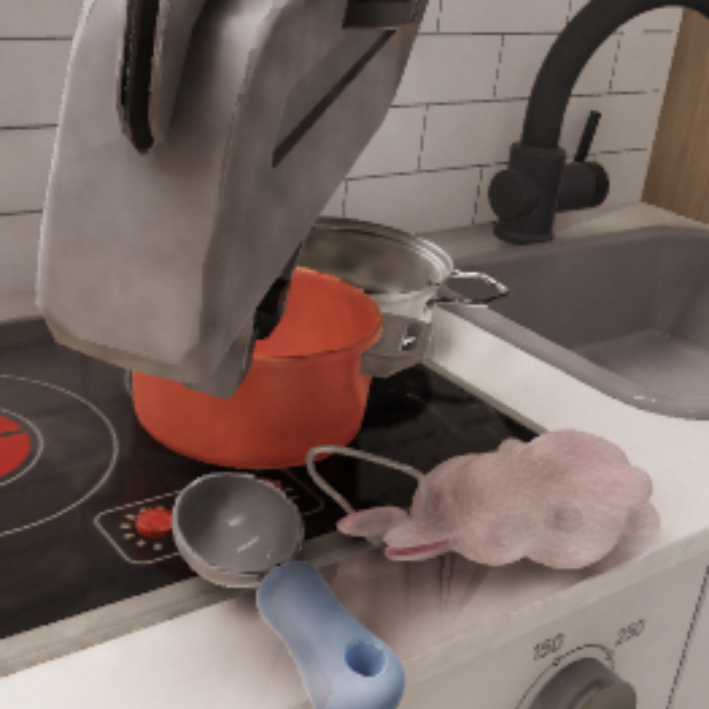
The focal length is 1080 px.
depth of the spot at (543, 421)
(in centimetres) No need to be exact.
Answer: About 41 cm
depth of the blue handled ladle @ (217, 537)
(in centimetres) No need to be exact.
Answer: About 30 cm
depth of the spot at (349, 117)
(in centimetres) No need to be exact.
Answer: About 29 cm
depth of the pink plush animal @ (556, 521)
(in centimetres) No need to be exact.
Answer: About 31 cm
depth of the spot at (144, 287)
(in centimetres) No need to be exact.
Answer: About 19 cm
depth of the spot at (225, 362)
(in centimetres) No need to be exact.
Answer: About 29 cm
Is the spot at (214, 22) more than 9 cm from where the picture was taken? Reply YES or NO.
Answer: YES
